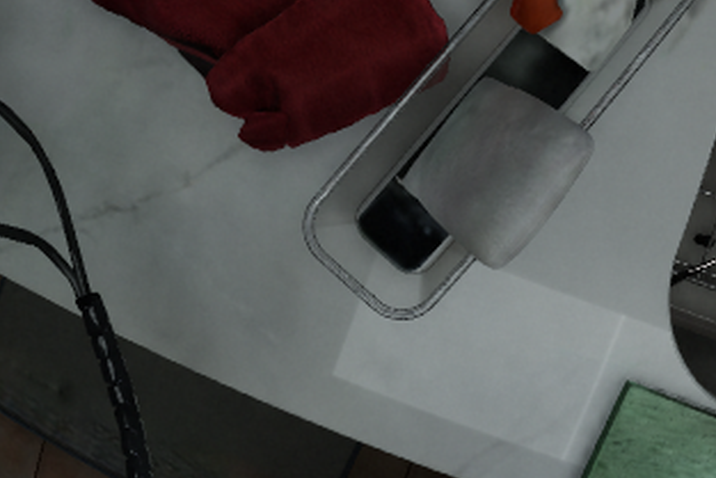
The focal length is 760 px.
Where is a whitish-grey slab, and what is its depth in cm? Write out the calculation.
Location: (502, 163)
Edges: (445, 228), (552, 107)
Apparent size = sqrt((552 - 445)^2 + (228 - 107)^2) = 162 px
Physical size ≈ 6.8 cm
Depth = focal length * physical size / apparent size = 760 * 6.8 / 162 = 31.9 cm
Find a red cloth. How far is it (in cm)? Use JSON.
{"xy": [248, 10], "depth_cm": 37.5}
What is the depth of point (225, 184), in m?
0.415
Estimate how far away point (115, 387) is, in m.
0.314
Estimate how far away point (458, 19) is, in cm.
40.0
